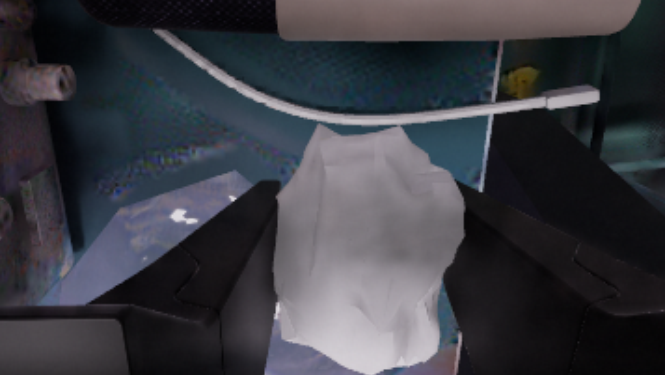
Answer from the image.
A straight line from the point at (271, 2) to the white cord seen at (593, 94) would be 10.0 centimeters long.
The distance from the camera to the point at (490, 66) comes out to 16.6 centimeters.
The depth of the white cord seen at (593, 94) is 16.4 centimeters.
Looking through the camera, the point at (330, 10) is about 13.1 centimeters away.
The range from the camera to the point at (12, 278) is 15.7 centimeters.
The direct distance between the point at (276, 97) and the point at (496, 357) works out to 11.0 centimeters.
